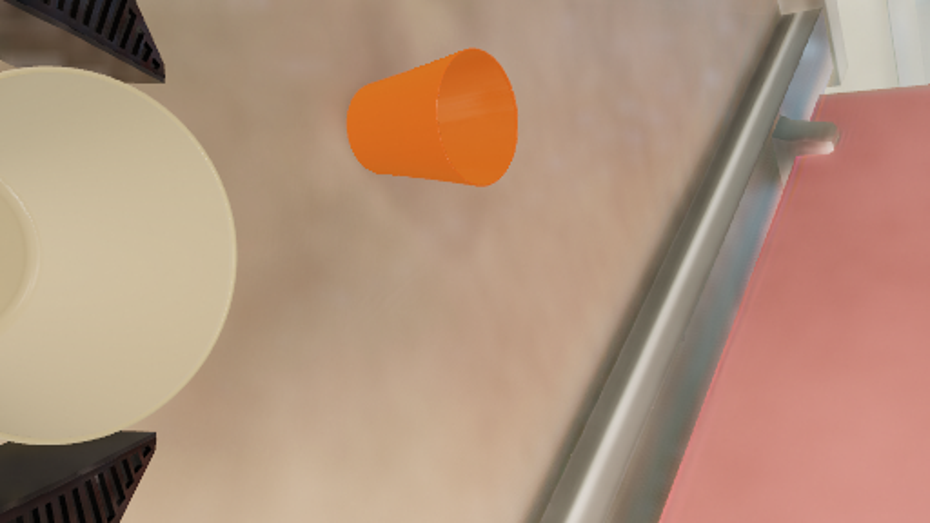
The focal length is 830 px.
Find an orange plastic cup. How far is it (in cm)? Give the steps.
Location: (467, 108)
Opposite edges: (358, 160), (515, 103)
Size in the image = sqrt((515 - 358)^2 + (160 - 103)^2) = 167 px
True size ≈ 10.4 cm
Depth = focal length * true size / size in the image = 830 * 10.4 / 167 = 51.7 cm
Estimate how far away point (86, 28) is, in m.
0.155
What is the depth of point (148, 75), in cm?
18.2
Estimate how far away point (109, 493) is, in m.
0.168
